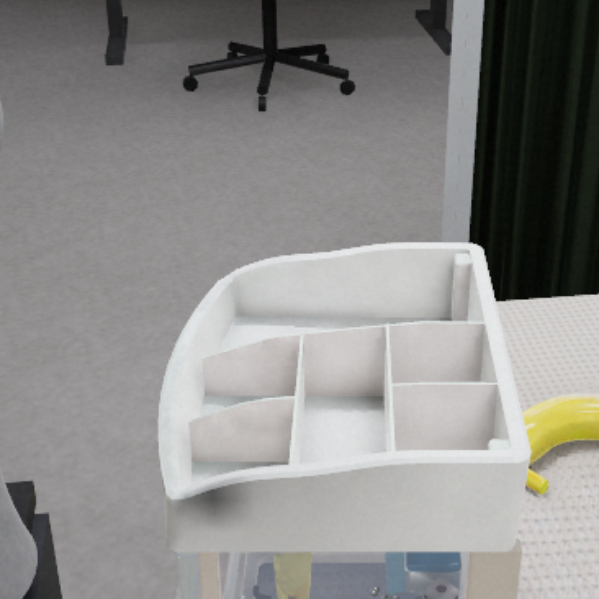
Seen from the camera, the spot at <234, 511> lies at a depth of forty-six centimetres.
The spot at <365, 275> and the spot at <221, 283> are nine centimetres apart.
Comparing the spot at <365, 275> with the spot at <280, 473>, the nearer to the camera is the spot at <280, 473>.
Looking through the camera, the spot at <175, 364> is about fifty-six centimetres away.
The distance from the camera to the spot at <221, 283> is sixty-three centimetres.
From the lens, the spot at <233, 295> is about sixty-four centimetres away.
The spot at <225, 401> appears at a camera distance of fifty-seven centimetres.
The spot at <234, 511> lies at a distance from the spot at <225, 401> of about eleven centimetres.
